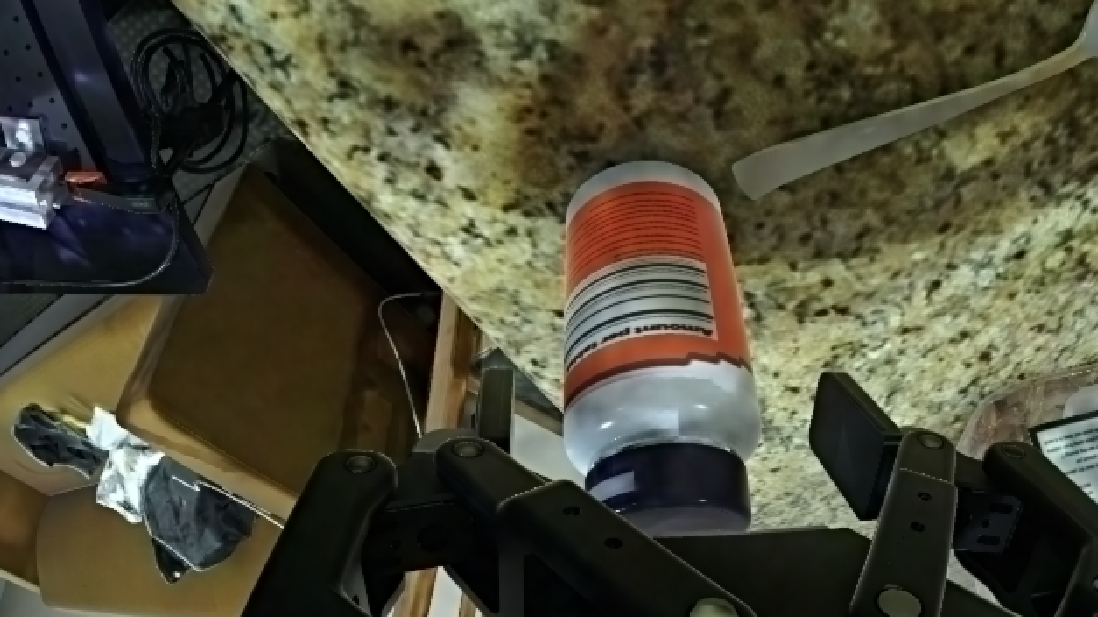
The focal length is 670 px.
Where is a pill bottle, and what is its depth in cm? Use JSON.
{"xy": [657, 353], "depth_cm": 15.2}
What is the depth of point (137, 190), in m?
0.452
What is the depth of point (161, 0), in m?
1.045
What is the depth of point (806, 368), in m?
0.281
